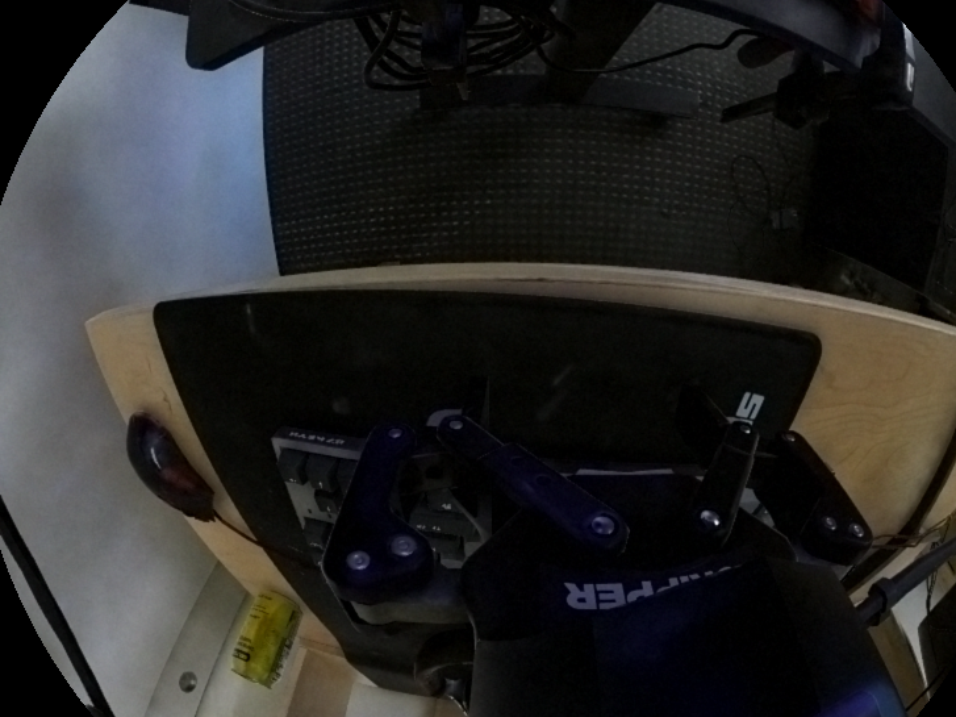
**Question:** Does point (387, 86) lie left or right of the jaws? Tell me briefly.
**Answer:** Easy: left.

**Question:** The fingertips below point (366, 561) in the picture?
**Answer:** No.

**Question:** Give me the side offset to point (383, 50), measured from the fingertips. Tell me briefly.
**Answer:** For point (383, 50): 0.118 meters left.

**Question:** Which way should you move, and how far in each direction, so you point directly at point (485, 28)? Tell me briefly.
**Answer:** Slide 0.060 meters left and 0.256 meters up.

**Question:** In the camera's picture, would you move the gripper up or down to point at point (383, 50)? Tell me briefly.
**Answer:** Up from the camera's view.

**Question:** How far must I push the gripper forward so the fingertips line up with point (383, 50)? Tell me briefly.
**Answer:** 0.080 meters ahead.

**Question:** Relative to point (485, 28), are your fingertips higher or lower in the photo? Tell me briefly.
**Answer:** The fingertips are lower in the photo.

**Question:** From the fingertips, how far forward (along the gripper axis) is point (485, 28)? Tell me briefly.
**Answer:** Estimated 0.167 meters.

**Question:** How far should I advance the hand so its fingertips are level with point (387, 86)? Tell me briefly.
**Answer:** Roughly 0.145 meters ahead of the tips.

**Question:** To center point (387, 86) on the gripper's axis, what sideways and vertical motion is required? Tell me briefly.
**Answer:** Move the gripper 0.138 meters left and 0.195 meters up.

